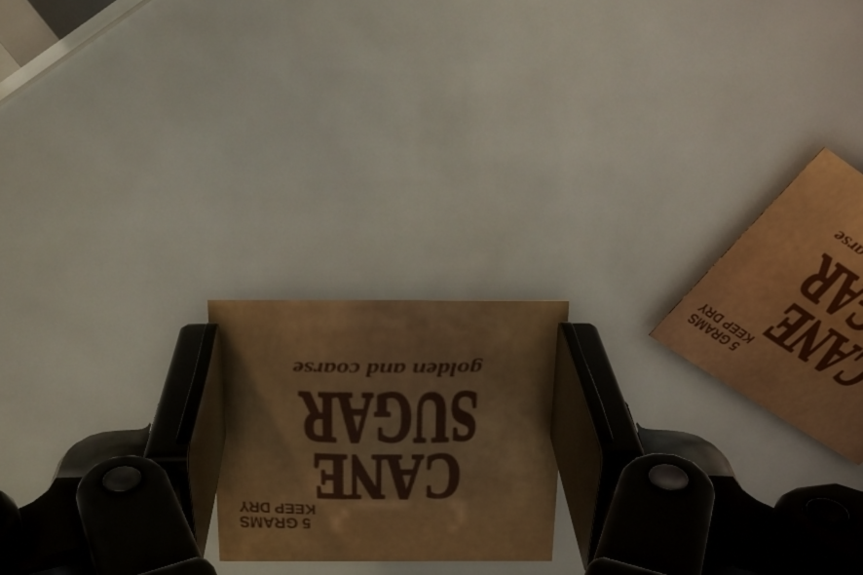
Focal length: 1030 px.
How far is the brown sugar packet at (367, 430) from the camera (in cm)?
17.7
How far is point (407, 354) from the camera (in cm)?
17.4
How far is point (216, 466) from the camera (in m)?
0.17
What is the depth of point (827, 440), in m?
0.22
